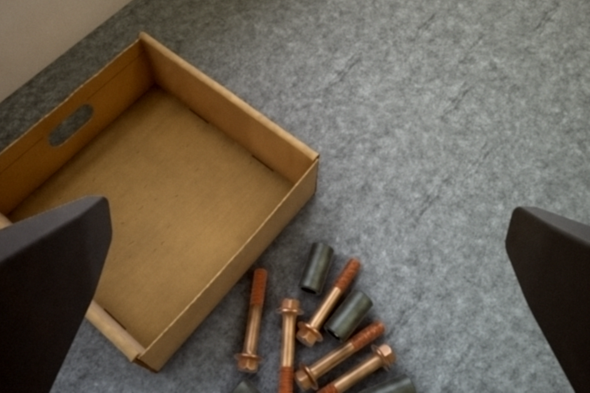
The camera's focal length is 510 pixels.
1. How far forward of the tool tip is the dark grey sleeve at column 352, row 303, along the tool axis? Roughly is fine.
~20 centimetres.
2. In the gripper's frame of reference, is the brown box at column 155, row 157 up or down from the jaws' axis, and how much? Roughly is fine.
10 centimetres down.
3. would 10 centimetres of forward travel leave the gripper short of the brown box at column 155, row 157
Yes.
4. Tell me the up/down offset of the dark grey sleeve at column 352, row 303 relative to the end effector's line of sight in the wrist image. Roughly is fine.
17 centimetres down.
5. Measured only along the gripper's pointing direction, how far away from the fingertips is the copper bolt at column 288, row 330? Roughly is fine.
~19 centimetres.
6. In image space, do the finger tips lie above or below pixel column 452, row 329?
Above.
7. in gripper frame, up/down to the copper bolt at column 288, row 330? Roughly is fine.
19 centimetres down.
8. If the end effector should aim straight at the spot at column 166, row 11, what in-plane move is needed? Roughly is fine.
12 centimetres left, 0 centimetres up.
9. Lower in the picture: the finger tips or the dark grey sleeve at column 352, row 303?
The dark grey sleeve at column 352, row 303.
